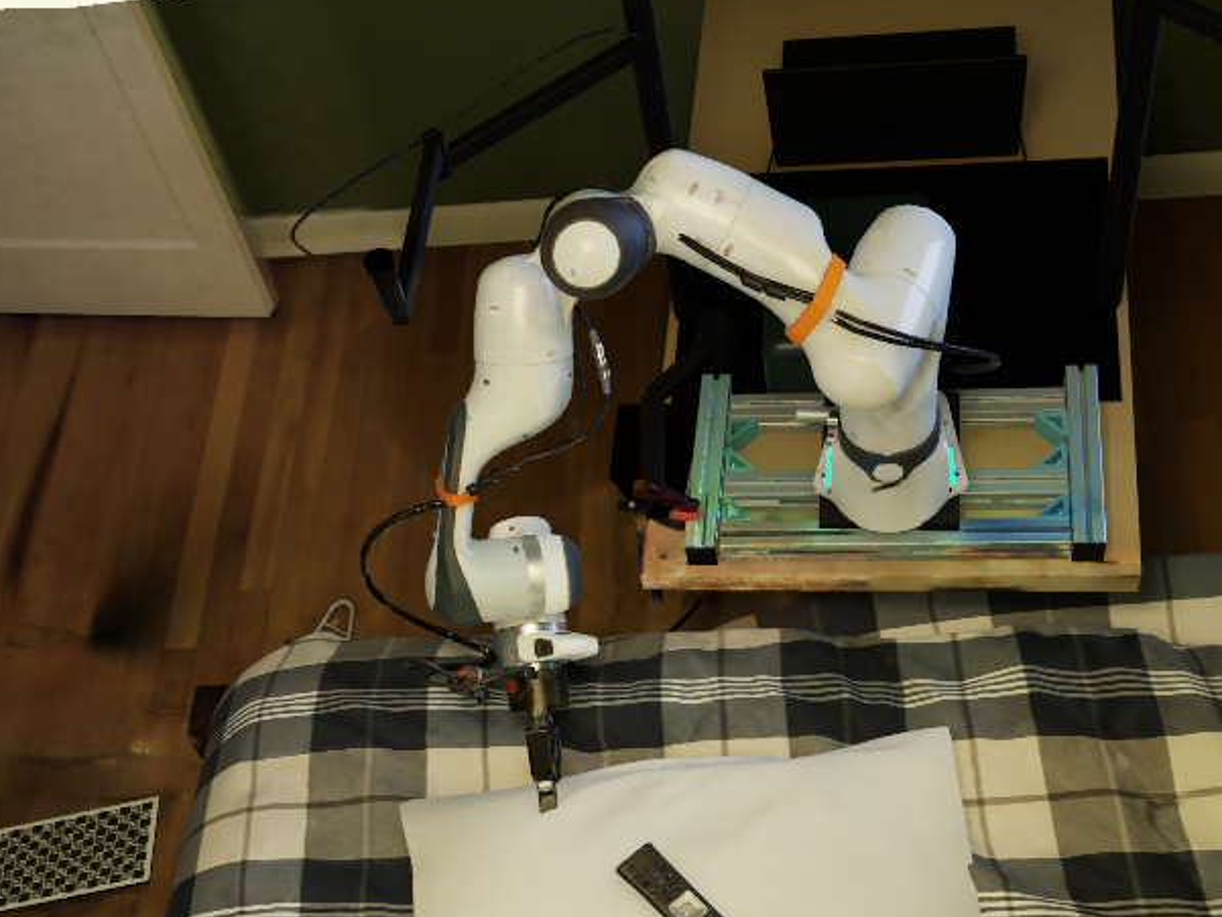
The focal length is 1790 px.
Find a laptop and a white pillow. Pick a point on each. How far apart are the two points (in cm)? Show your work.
Laptop: pixel (934, 96), depth ≈ 240.1 cm
White pillow: pixel (822, 840), depth ≈ 204.6 cm
Difference in the image plane ≈ 97.7 cm
Depth difference = 240.1 − 204.6 = 35.5 cm
Straight-line distance = √(difference in the image plane² + depth difference²) = √(97.7² + 35.5²) = 103.9 cm
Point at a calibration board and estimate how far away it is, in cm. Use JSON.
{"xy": [43, 869], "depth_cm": 301.0}
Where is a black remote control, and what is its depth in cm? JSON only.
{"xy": [674, 903], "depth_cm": 199.1}
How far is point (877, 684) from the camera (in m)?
2.247
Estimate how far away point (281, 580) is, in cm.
328.9
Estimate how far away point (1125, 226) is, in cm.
223.4
